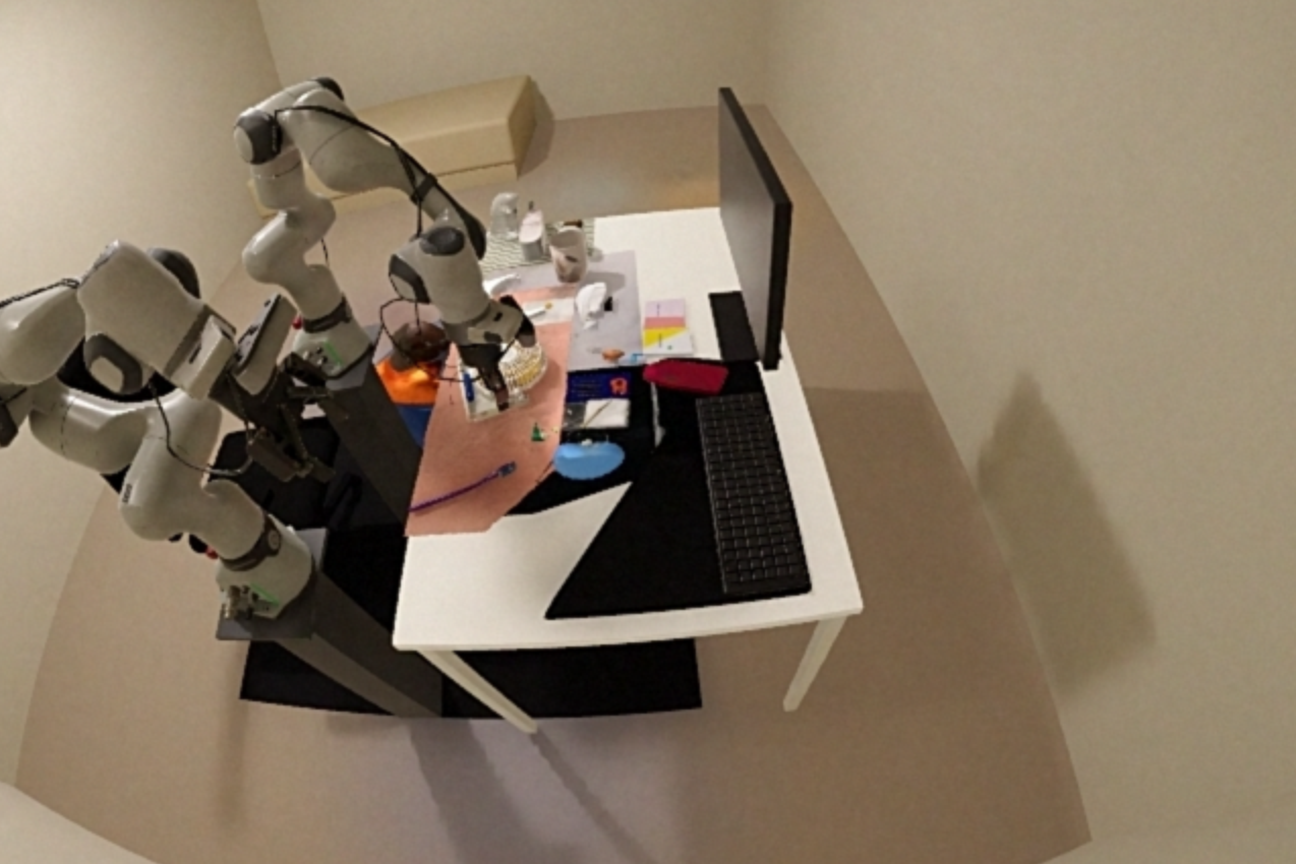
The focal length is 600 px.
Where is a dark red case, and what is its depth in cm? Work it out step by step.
Position in the image: (664, 373)
Endpoints: (644, 369), (723, 381)
Span in the image = √((723 - 644)² + (381 - 369)²) = 80 px
True span ≈ 16.3 cm
Distance = focal length · true span / span in the image = 600 · 16.3 / 80 = 122.2 cm
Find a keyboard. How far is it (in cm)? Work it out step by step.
Position in the image: (766, 521)
Endpoints: (710, 498), (785, 487)
Span in the image = √((785 - 710)² + (498 - 487)²) = 76 px
True span ≈ 12.8 cm
Distance = focal length · true span / span in the image = 600 · 12.8 / 76 = 101.1 cm
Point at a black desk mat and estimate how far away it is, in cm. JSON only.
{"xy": [631, 560], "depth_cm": 93.7}
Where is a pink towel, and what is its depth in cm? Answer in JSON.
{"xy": [470, 460], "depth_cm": 108.0}
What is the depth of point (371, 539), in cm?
170.8
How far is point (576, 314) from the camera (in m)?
1.363
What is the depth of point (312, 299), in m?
1.108
